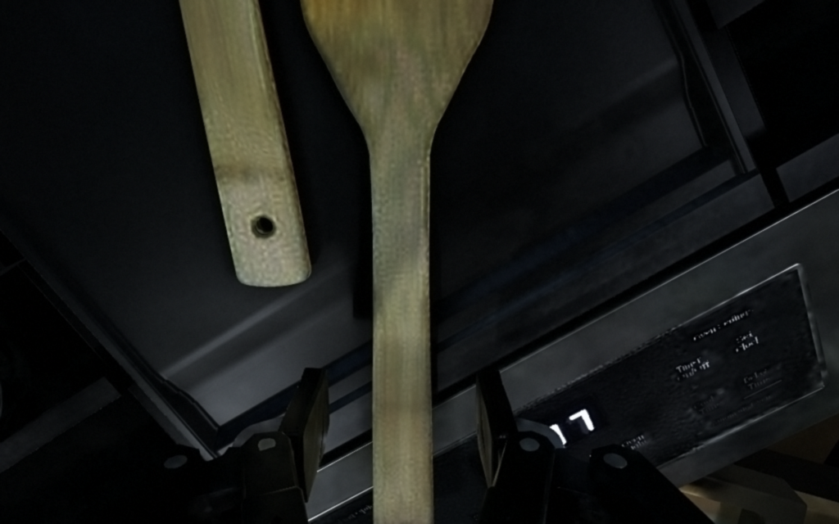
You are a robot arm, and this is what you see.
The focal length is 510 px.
closer object to fingertips the wooden flat spatula at (399, 70) vs the spot at (161, 64) ... The wooden flat spatula at (399, 70).
planar end effector move to the wooden spoon at (241, 58) ... Left: 0.05 metres and up: 0.11 metres.
camera-to-wooden spoon at (241, 58) distance ... 0.16 metres.
